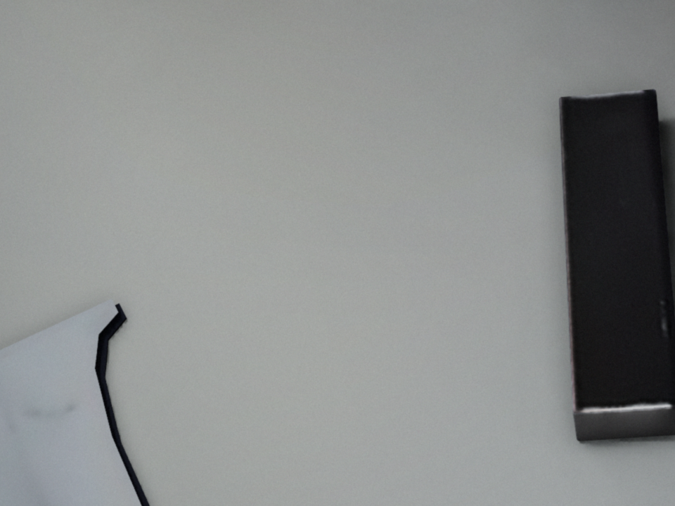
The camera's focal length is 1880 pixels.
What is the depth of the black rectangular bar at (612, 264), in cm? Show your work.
True size ≈ 4.1 cm
Opposite edges: (566, 268), (670, 261)
Apparent size = √((670 − 566)² + (268 − 261)²) = 104 px
Depth = focal length × true size ÷ apparent size = 1880 × 4.1 ÷ 104 = 74.1 cm
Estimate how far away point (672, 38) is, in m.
0.835
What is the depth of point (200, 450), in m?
0.745
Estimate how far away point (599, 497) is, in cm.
70.8
